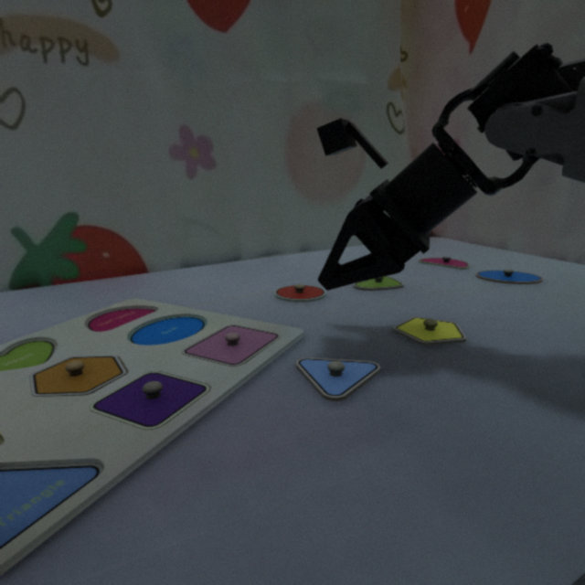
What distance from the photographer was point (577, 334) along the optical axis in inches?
16.85

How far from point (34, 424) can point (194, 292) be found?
1.009 ft

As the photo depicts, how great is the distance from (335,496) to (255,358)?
16.0 centimetres

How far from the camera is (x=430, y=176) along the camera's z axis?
35.4cm

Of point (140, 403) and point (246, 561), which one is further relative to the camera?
point (140, 403)

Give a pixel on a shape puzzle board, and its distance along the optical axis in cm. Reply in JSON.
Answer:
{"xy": [48, 462], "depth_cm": 24.4}

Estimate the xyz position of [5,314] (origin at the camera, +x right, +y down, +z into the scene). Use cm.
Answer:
(-32.2, 2.5, 49.0)

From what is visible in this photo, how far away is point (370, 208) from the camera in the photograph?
1.224 ft

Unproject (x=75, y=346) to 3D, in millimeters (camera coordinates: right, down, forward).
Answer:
(-194, 49, 392)

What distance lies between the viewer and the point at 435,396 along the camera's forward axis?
318 mm

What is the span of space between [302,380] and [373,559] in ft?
0.53

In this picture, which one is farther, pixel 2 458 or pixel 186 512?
pixel 2 458

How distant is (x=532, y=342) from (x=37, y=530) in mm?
404

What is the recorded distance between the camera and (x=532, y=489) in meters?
0.23

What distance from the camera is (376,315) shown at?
1.577 ft

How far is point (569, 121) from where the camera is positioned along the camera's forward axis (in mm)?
290

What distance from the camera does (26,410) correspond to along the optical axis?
292 mm

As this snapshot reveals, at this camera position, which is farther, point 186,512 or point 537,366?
point 537,366
